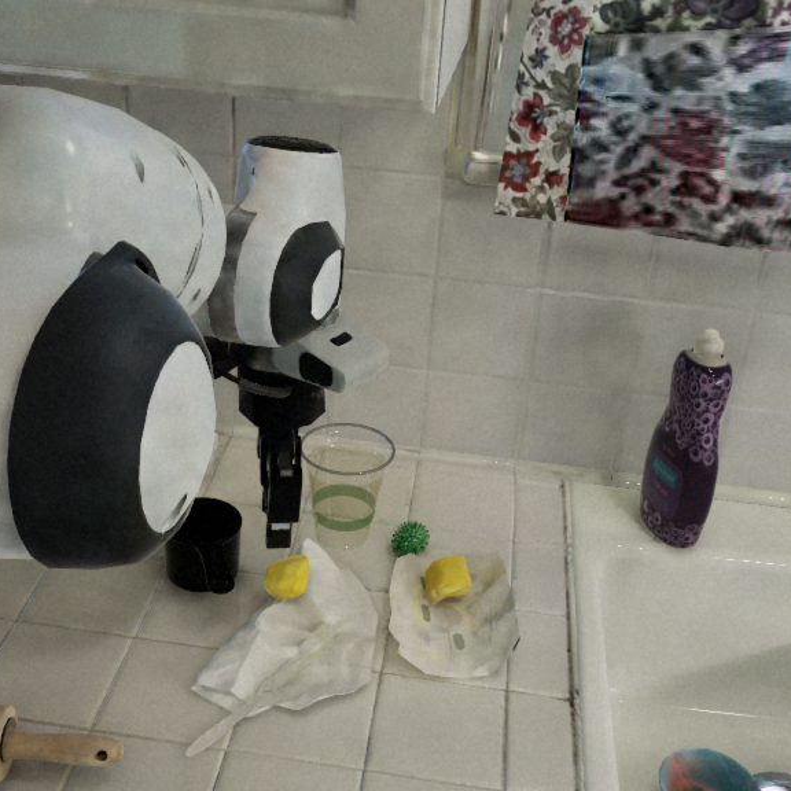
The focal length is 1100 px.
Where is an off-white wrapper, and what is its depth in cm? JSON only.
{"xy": [446, 632], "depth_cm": 101.1}
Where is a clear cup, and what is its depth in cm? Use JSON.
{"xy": [360, 462], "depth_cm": 112.5}
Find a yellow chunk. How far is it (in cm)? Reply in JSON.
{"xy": [294, 571], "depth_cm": 99.7}
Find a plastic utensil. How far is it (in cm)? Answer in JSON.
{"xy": [194, 749], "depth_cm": 87.2}
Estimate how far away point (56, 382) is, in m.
0.35
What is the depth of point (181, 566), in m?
1.02
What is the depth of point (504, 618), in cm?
98.9
